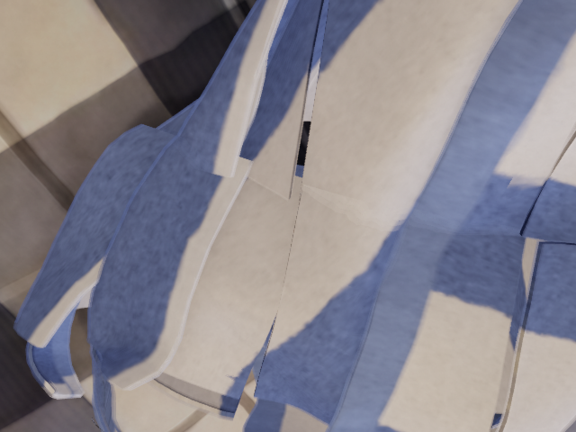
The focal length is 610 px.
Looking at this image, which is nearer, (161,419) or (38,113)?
(38,113)

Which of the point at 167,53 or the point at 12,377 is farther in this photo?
the point at 12,377

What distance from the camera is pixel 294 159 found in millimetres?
245

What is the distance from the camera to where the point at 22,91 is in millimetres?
330

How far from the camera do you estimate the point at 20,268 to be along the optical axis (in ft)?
1.249

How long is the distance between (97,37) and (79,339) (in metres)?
0.195

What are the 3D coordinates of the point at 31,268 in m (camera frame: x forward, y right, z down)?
(0.382, -0.158, 0.033)

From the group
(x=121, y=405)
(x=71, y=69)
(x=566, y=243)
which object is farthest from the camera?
(x=121, y=405)

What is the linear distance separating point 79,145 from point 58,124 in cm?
1.6

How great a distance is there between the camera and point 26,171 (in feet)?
1.150

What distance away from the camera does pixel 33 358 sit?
0.324 m

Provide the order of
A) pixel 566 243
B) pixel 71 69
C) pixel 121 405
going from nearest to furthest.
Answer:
pixel 566 243, pixel 71 69, pixel 121 405

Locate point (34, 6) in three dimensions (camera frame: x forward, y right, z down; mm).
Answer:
(316, -129, -107)

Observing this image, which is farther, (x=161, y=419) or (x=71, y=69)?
(x=161, y=419)

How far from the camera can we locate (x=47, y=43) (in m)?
0.324

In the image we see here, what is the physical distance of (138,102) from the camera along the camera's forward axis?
351mm

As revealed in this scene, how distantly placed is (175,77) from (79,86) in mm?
52

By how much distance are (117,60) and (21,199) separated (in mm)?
99

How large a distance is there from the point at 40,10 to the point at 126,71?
2.03 inches

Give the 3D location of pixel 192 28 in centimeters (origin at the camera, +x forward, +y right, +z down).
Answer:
(34.6, -5.4, -10.6)

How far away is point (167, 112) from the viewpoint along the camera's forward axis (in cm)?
35.9

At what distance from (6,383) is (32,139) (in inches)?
6.55

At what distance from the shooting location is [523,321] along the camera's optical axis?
257 millimetres
